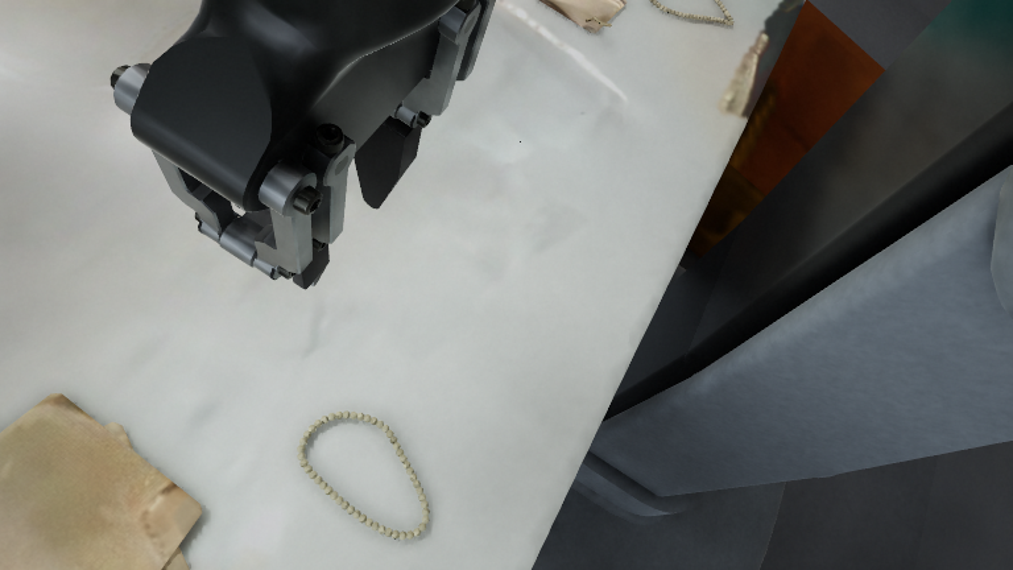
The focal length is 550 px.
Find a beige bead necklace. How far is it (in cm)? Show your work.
Pixel: (313, 428)
Opposite edges: (316, 419), (425, 528)
Size in pixels = √((425 − 316)² + (528 − 419)²) = 154 px
True size ≈ 7.4 cm
Distance = focal length × true size / size in pixels = 550 × 7.4 / 154 = 26.4 cm
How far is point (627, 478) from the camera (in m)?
0.641
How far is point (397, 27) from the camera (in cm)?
9.2
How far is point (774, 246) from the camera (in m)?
0.356
